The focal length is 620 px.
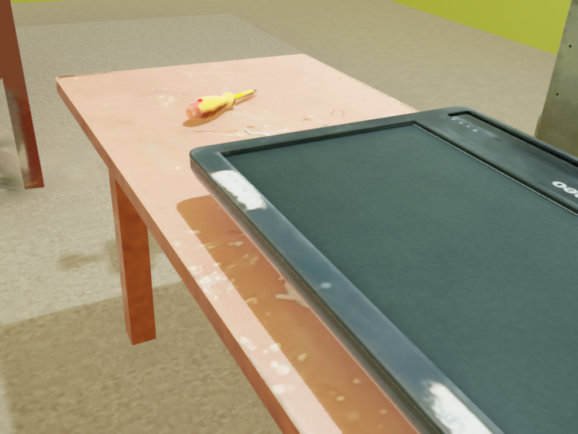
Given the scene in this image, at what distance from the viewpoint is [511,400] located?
0.340m

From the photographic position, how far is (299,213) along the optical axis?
1.676ft

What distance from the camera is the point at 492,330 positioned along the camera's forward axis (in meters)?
0.391

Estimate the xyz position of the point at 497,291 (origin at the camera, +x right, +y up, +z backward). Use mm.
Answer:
(143, -51, -427)

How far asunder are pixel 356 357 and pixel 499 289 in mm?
122

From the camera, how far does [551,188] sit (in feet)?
1.840

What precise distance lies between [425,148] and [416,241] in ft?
0.616

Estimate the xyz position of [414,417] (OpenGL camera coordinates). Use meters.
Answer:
(0.067, -0.108, -0.334)

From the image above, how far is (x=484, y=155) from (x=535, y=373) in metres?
0.305

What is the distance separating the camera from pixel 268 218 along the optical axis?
0.491 metres

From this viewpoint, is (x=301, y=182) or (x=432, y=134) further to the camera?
(x=432, y=134)

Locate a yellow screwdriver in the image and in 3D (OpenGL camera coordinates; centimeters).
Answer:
[210,103], at (-10.1, 14.6, -80.1)

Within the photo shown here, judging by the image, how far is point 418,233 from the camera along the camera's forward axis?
0.491 m

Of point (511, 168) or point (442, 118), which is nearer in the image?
point (511, 168)

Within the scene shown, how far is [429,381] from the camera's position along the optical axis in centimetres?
34.3

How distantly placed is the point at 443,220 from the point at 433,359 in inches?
6.79

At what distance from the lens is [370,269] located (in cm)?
44.4
